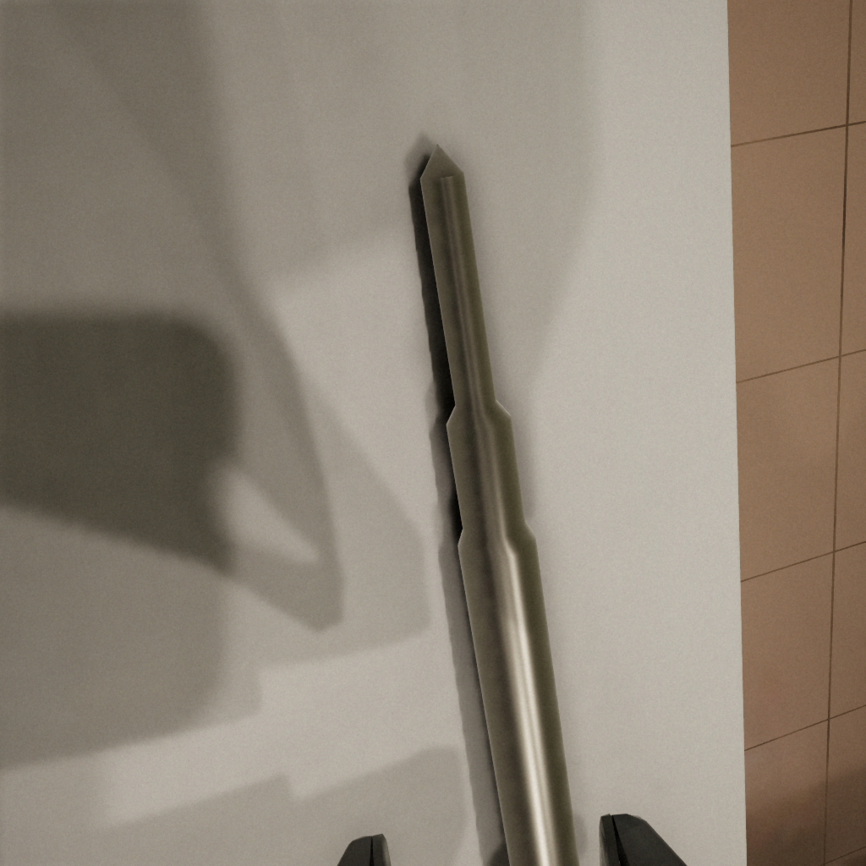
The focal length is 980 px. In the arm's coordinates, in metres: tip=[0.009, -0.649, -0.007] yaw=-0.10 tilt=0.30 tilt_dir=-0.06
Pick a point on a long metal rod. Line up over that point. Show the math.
Long metal rod: pixel (525, 754)
Spot straight below the gripper: (394, 706)
Error right in the picture: about 0.012 m
Error up in the picture: about -0.004 m
Picture right, in the arm's axes = (cos(yaw), sin(yaw)) = (cos(-0.10), sin(-0.10)) = (0.995, -0.100)
Picture up, in the arm's axes = (-sin(yaw), cos(yaw)) = (0.100, 0.995)
Move = error right * picture right + error up * picture up = 0.012 * (0.995, -0.100) + (-0.004) * (0.100, 0.995) = (0.012, -0.005) m
New position = tip + move = (0.009, -0.649) + (0.012, -0.005) = (0.021, -0.654) m
Distance to move = sqrt(0.012^2 + (-0.005)^2) = 0.013 m
Lined up before the move (within 0.02 m)? 0.013 < 0.02, so yes
